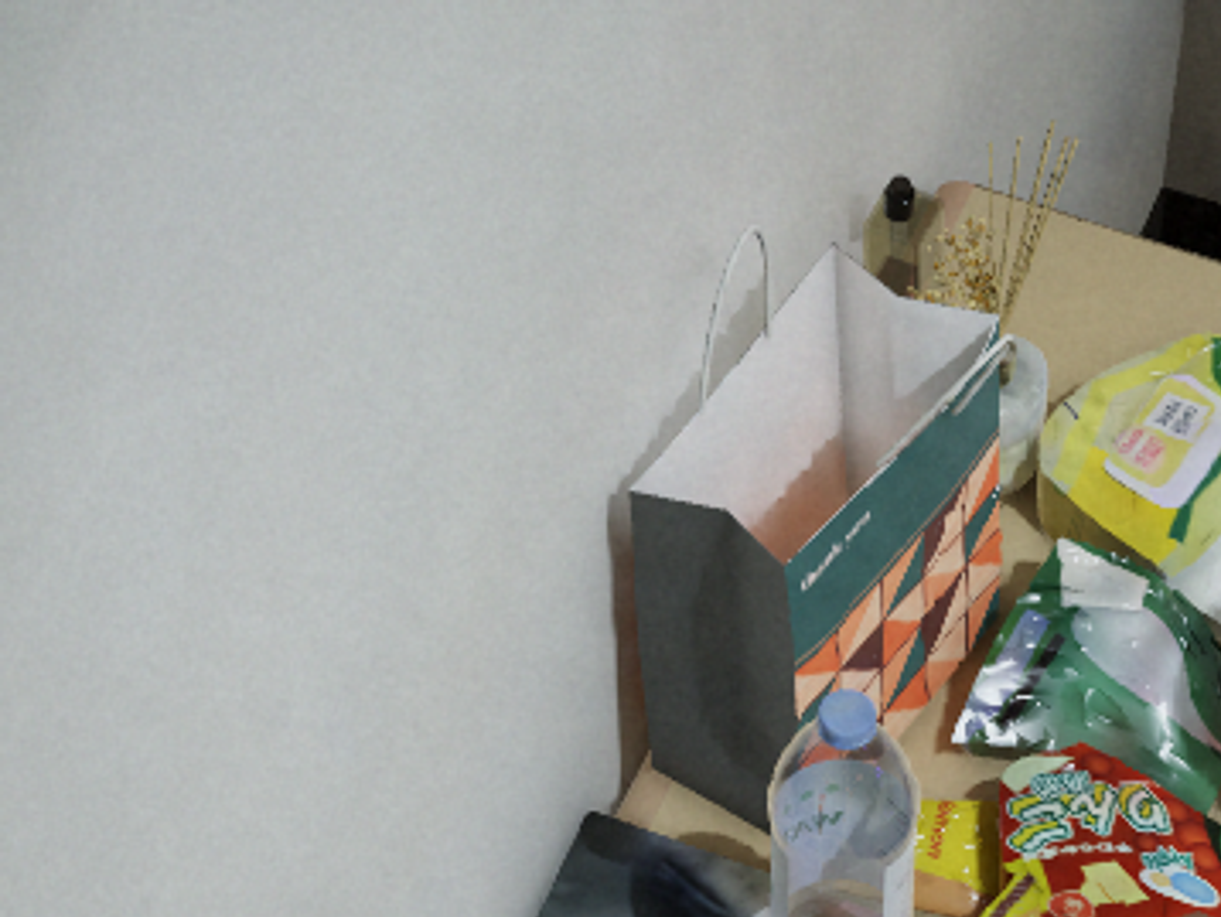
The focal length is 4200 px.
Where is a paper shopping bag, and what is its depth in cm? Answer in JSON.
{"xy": [830, 526], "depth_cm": 226.1}
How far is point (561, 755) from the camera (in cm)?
237.6
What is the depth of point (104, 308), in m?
1.550
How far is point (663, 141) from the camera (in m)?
2.172
